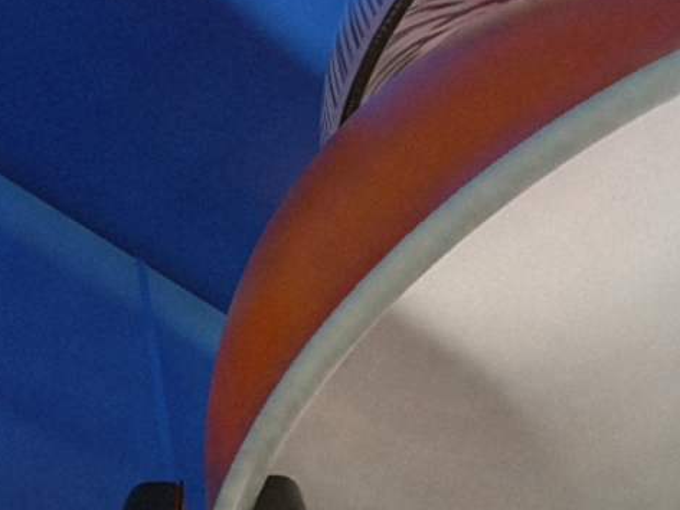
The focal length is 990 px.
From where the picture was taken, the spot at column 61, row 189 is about 7.9 inches away.
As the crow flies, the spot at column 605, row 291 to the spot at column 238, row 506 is 3.5 inches.
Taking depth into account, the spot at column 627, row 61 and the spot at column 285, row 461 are 3.1 inches apart.
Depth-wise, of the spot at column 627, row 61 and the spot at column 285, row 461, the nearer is the spot at column 627, row 61.
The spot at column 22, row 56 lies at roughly 7.1 inches from the camera.
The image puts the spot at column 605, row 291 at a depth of 6.2 inches.
